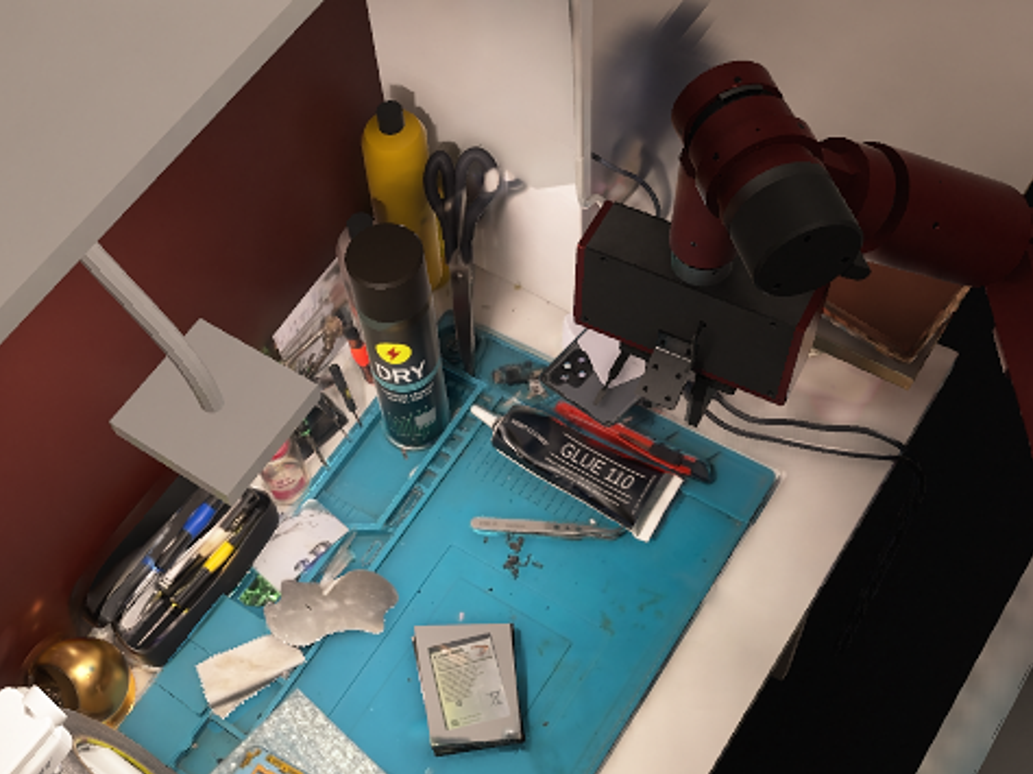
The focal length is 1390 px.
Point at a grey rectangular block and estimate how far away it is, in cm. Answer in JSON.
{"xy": [447, 657], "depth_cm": 99.5}
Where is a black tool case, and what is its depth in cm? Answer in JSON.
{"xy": [129, 567], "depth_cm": 105.4}
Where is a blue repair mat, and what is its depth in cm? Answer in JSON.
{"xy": [567, 694], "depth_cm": 98.8}
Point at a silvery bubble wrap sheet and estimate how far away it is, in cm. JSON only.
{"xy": [308, 729], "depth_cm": 99.6}
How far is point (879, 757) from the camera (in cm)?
166.4
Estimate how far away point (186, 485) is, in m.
1.04
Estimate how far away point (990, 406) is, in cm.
188.1
